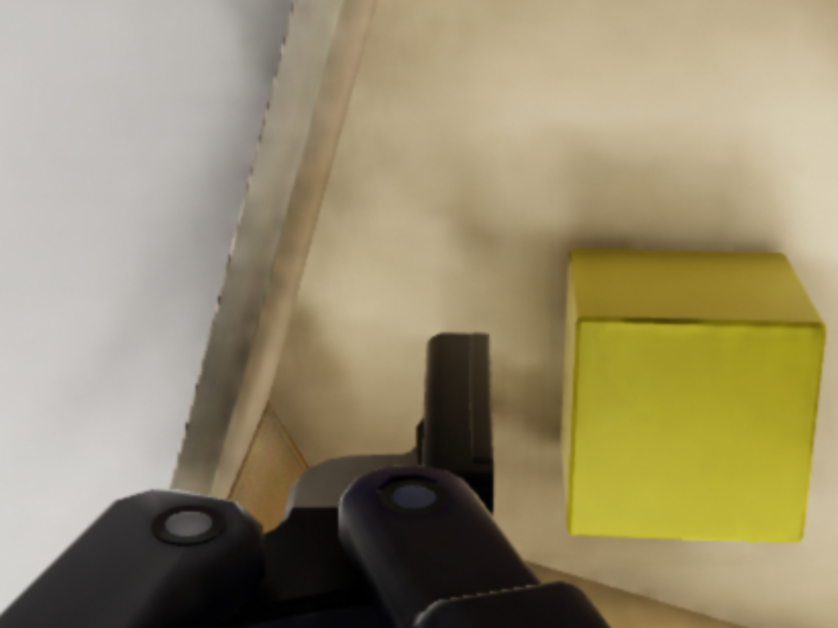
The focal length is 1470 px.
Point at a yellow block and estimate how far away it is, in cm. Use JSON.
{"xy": [700, 461], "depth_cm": 17.9}
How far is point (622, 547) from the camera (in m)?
0.216
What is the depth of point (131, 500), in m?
0.121
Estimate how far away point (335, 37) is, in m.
0.135
